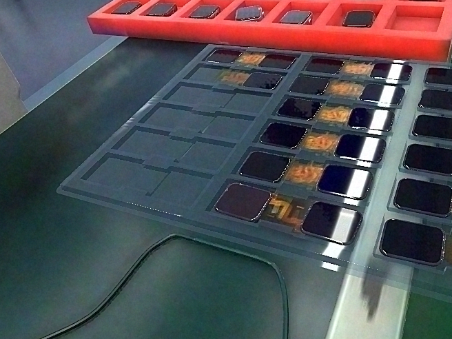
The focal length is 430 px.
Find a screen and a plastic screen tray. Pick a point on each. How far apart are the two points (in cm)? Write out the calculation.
Screen: at (403, 69), depth: about 44.9 cm
Plastic screen tray: at (220, 134), depth: about 41.3 cm
Offset across the image: about 20.1 cm
Depth offset = 44.9 - 41.3 = 3.6 cm
Total distance = sqrt(offset across the image^2 + depth offset^2) = sqrt(20.1^2 + 3.6^2) = 20.4 cm
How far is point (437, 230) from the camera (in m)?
0.290
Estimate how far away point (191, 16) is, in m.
0.588
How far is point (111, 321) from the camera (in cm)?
27.8
